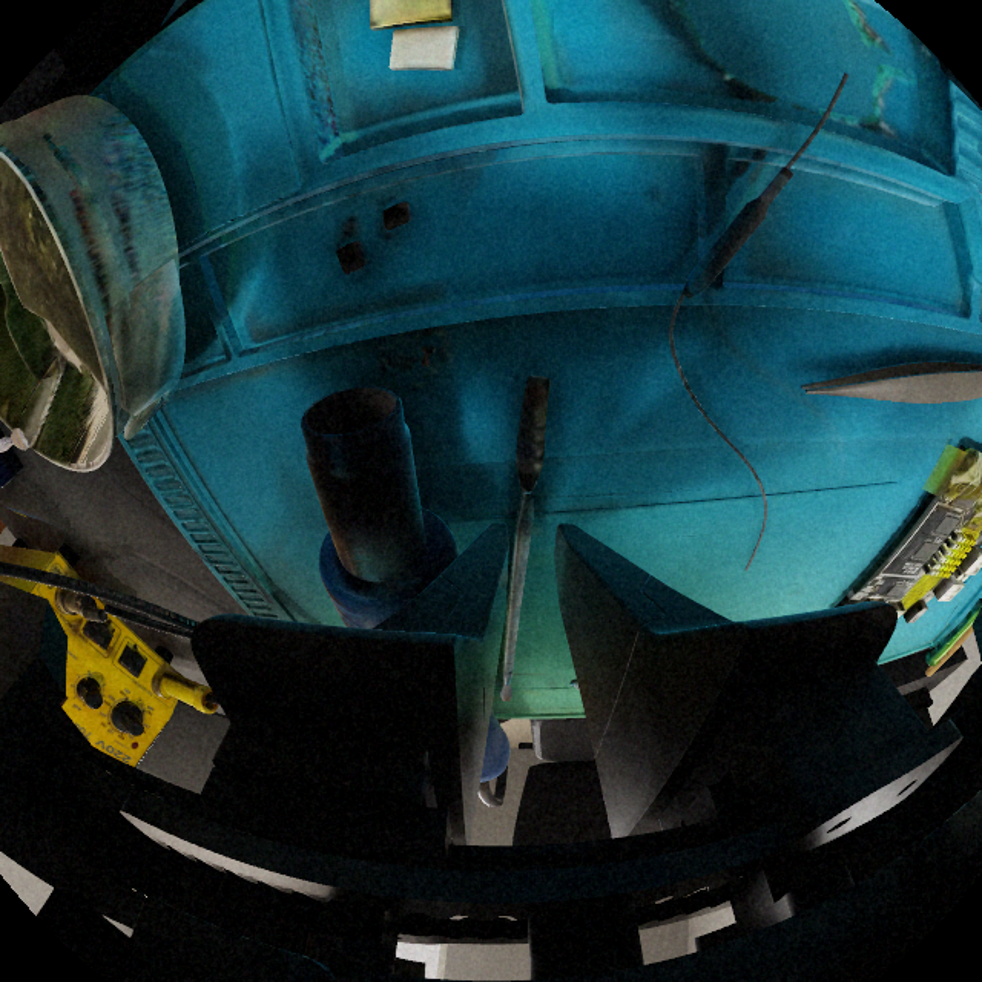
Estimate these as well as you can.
(1) How far apart sideways are the gripper tips and the surface at (178, 490), and in what direction?
Solution: left 12.0 centimeters
(2) How far apart sideways are the gripper tips and the surface at (714, 545), and in what direction?
Solution: right 5.8 centimeters
(3) How far apart sideways are the gripper tips and the surface at (227, 439), and in what direction?
Solution: left 8.6 centimeters
(4) Before grasping, in my camera's picture, do I need to go up or down to point straight at the surface at (227, 439)?
Solution: up
(5) By how much should the gripper move forward to bring its tips level with the surface at (178, 490)?
Solution: ~1.7 centimeters
(6) How much more forward travel do the fingers need to be level with the surface at (227, 439)?
Solution: ~0.8 centimeters
